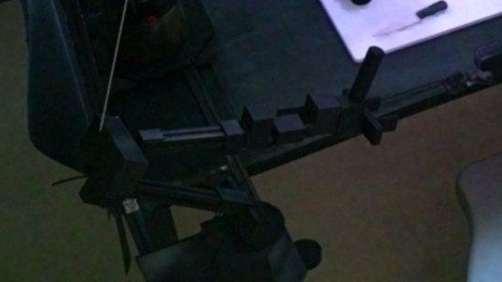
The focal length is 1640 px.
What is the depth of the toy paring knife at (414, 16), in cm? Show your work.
Actual span ≈ 13.5 cm
Edges: (372, 36), (446, 3)
Apparent span = √((446 − 372)² + (36 − 3)²) = 81 px
Distance = focal length × actual span ÷ apparent span = 1640 × 13.5 ÷ 81 = 273.3 cm
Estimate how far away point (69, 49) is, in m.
2.254
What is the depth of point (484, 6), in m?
2.692
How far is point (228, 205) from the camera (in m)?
2.209
